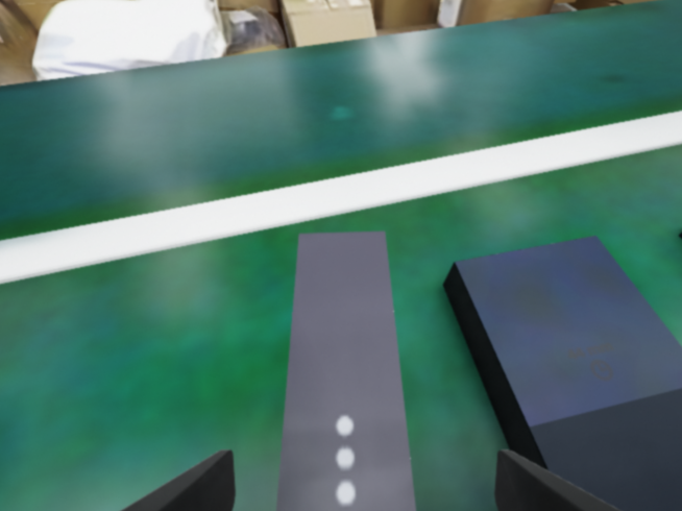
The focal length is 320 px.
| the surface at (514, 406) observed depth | 16 centimeters |
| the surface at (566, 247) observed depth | 21 centimeters |
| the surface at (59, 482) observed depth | 18 centimeters |
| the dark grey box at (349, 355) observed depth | 10 centimeters |
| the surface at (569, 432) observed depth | 15 centimeters |
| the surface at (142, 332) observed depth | 23 centimeters |
